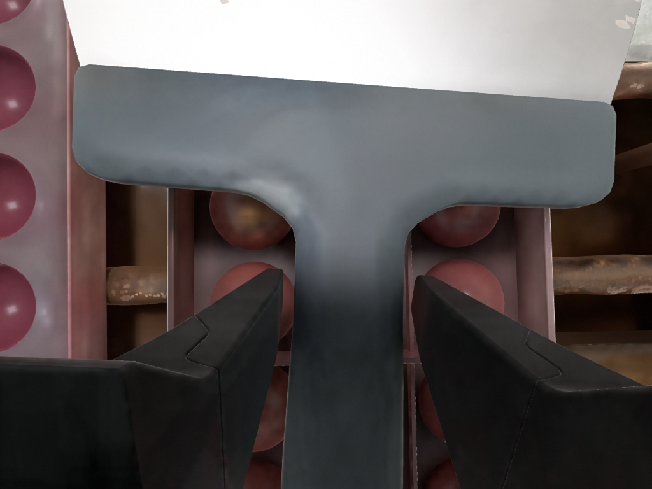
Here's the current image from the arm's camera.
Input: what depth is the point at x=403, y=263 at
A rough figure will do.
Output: 10 cm.
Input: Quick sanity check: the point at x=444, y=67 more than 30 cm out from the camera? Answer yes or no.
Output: No.
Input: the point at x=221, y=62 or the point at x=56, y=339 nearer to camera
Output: The point at x=221, y=62.
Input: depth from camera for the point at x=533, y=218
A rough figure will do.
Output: 16 cm.
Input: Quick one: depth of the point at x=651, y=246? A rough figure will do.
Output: 33 cm.
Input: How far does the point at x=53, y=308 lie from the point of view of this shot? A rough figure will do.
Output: 15 cm.
